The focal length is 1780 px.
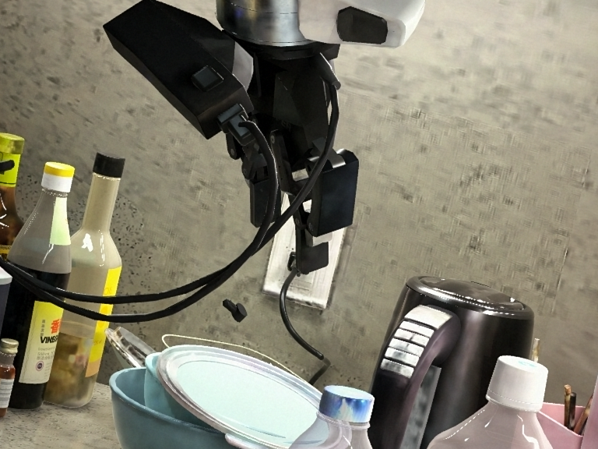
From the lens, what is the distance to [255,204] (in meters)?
1.238

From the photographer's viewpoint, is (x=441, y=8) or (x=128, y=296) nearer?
(x=128, y=296)

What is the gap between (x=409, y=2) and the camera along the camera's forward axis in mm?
1094

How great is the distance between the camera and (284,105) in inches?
44.53

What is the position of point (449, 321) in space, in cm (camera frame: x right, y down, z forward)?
(13.4, 8.6, 158.6)

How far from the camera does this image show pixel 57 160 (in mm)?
1980

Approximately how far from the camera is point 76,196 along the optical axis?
1980 mm

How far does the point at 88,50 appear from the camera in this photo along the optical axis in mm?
1961

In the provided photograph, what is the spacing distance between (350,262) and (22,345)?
1.206 feet

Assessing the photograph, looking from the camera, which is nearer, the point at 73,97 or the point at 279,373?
the point at 279,373

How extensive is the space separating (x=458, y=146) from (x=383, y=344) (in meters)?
0.316

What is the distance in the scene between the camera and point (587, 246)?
6.169 ft

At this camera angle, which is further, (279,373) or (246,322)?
(246,322)

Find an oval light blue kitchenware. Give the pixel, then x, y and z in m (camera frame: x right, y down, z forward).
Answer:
[230, 383], at (-0.063, 0.145, 1.634)

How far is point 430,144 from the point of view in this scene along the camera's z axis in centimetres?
190.1

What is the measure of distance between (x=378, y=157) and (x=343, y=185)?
0.777 metres

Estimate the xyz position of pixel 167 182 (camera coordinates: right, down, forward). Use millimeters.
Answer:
(-145, -46, 1959)

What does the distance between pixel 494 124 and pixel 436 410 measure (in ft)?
1.310
